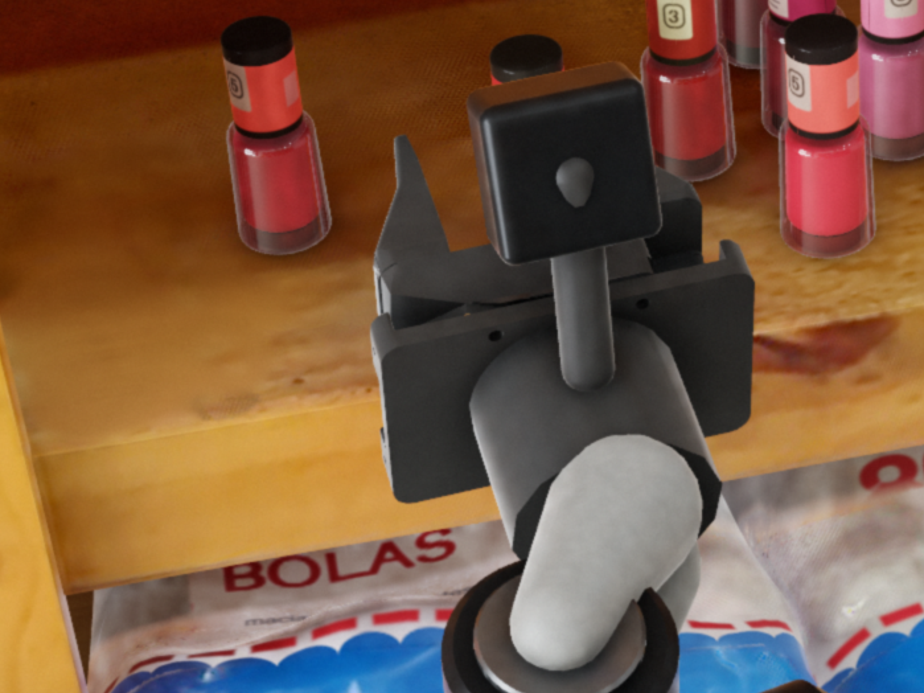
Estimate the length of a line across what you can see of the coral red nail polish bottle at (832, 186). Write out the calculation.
Physical span ~ 2.9 cm
Edges: (779, 189), (873, 184)
Span in the image = sqrt((873 - 779)**2 + (189 - 184)**2) = 94 px
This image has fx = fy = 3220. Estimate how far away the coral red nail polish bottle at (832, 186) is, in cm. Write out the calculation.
Depth = focal length * physical span / span in the image = 3220 * 2.9 / 94 = 99.3 cm
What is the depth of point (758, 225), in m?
1.009
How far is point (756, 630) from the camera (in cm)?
104.4
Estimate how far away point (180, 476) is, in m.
0.954
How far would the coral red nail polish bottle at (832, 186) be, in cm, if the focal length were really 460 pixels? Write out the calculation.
Depth = focal length * physical span / span in the image = 460 * 2.9 / 94 = 14.2 cm
